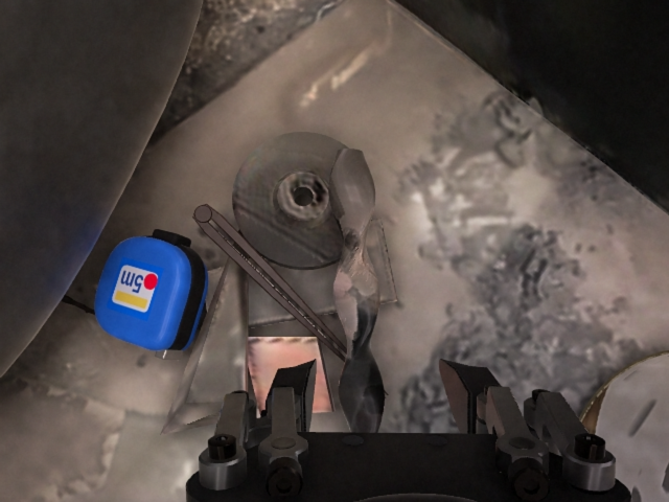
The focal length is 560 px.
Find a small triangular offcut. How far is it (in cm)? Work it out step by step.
Pixel: (217, 346)
Edge pixels: (194, 345), (247, 365)
Apparent size = sqrt((247 - 194)**2 + (365 - 345)**2) = 57 px
True size ~ 3.4 cm
Depth = focal length * true size / apparent size = 560 * 3.4 / 57 = 33.4 cm
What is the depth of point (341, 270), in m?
0.302
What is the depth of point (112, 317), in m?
0.314
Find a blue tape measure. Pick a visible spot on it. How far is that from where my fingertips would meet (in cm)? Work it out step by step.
Where the fingertips would meet: pixel (377, 365), depth ~ 23.4 cm
Blue tape measure: pixel (154, 309), depth ~ 30.6 cm
Forward = object depth - fingertip depth = 30.6 - 23.4 = 7.2 cm
Right of the fingertips ~ -11.6 cm
Down from the fingertips ~ -1.6 cm
Distance = sqrt(forward**2 + right**2 + down**2) = sqrt(7.2**2 + (-11.6)**2 + (-1.6)**2) = 13.7 cm
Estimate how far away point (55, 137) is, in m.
0.219
